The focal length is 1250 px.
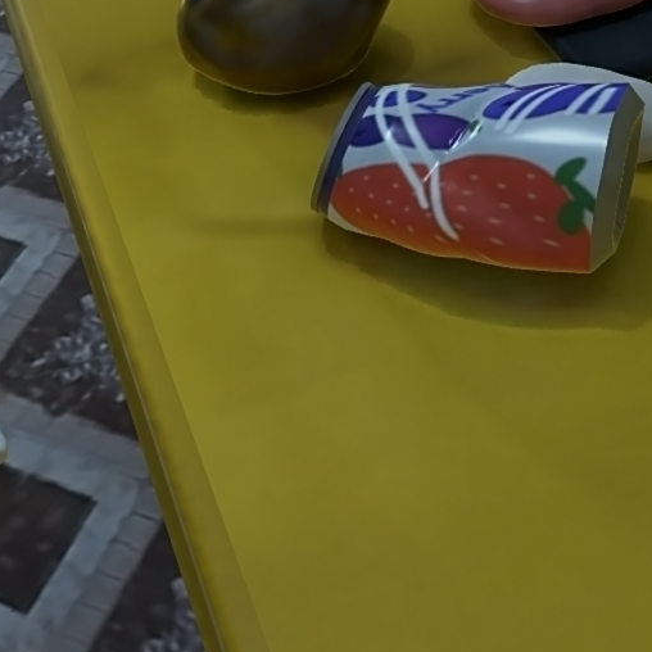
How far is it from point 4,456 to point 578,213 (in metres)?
0.21

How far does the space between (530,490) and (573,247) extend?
8.6 centimetres

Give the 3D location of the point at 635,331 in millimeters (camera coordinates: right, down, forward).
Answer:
(110, 2, 453)

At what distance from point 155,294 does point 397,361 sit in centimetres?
10.2

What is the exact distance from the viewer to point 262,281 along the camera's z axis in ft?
1.60

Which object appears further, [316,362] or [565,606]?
[316,362]

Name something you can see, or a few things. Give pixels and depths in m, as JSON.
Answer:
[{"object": "dented drink can", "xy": [460, 182], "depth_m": 0.440}]

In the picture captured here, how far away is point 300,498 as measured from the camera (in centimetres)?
42.0

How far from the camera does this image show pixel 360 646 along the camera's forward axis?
15.11 inches

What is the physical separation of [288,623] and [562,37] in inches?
11.59

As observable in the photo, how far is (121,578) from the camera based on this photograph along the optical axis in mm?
811

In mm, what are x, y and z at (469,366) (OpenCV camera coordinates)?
(51, 14, 450)

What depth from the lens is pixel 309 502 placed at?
1.375 ft

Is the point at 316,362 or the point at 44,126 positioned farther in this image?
the point at 44,126

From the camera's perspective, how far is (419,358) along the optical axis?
1.491 ft

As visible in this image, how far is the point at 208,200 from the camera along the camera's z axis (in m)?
0.52

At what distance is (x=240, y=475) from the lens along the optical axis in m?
0.43

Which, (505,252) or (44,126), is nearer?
(505,252)
